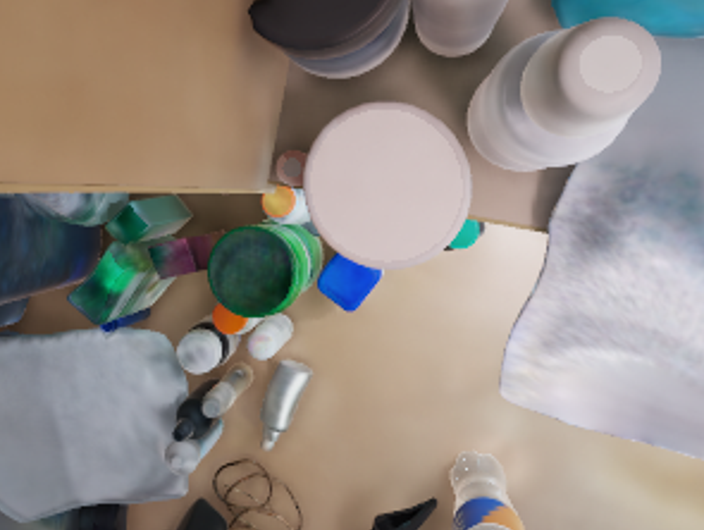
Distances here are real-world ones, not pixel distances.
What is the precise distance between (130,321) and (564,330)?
606mm

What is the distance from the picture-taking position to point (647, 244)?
30.2 centimetres

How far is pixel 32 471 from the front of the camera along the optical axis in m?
0.78

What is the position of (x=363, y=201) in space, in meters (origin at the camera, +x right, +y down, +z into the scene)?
(0.003, -0.028, 0.262)

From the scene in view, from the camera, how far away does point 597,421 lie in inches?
13.47

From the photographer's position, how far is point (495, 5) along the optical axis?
0.728 ft

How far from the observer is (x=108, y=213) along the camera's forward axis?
2.420 feet

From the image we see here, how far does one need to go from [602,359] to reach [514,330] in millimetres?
47

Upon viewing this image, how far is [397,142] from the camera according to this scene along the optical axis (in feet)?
0.84

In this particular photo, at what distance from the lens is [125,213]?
0.69 meters

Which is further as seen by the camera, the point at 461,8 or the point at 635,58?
the point at 461,8

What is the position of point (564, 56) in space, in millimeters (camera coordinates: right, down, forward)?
(51, -53, 159)

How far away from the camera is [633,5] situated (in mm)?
259

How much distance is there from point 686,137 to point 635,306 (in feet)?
0.26

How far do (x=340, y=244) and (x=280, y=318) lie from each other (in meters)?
0.55

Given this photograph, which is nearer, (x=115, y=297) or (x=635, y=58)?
(x=635, y=58)

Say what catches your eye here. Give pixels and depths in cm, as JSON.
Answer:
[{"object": "clear water bottle", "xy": [480, 528], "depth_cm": 63.7}, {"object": "black case", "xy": [194, 526], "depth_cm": 82.0}, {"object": "white bottle", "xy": [550, 122], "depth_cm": 18.3}, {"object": "white cream jar", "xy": [392, 153], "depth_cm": 25.8}, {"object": "green jar", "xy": [270, 285], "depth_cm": 63.8}]

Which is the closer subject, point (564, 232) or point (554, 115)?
point (554, 115)
